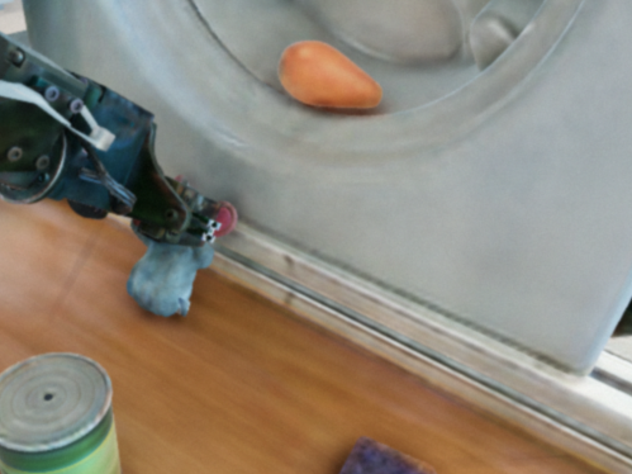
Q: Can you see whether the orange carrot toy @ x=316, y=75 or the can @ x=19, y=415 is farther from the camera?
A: orange carrot toy
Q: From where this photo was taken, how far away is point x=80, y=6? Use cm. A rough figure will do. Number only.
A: 34
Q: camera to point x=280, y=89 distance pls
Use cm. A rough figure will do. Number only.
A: 35
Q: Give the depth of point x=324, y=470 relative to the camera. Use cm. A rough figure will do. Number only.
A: 27
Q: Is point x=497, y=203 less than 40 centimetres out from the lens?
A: yes
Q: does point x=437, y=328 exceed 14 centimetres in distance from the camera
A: yes
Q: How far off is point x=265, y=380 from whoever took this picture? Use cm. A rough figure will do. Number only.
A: 31
